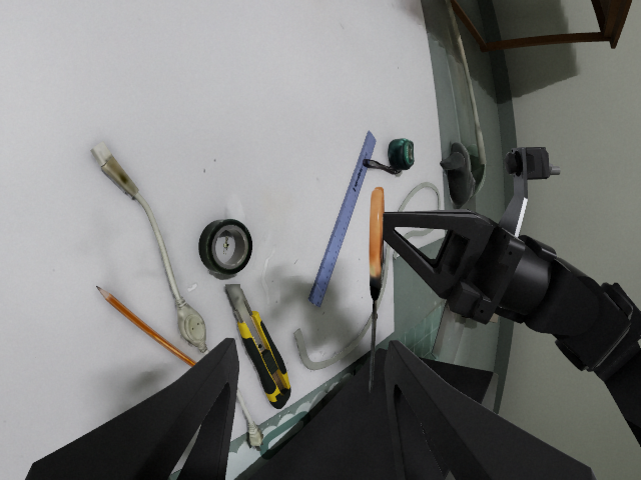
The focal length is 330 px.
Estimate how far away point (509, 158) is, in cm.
22.1
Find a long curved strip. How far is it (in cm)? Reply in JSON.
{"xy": [300, 339], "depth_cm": 43.8}
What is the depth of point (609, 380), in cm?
36.5
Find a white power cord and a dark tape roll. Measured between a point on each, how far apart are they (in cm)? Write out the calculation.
White power cord: at (188, 330), depth ~ 29.8 cm
Dark tape roll: at (241, 248), depth ~ 35.1 cm
Difference across the image ~ 9.0 cm
Depth difference = 35.1 - 29.8 = 5.3 cm
Straight-line distance = sqrt(difference across the image**2 + depth difference**2) = sqrt(9.0**2 + 5.3**2) = 10.4 cm
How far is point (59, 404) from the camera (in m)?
0.206
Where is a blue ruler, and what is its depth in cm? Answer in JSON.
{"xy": [321, 288], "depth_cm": 47.5}
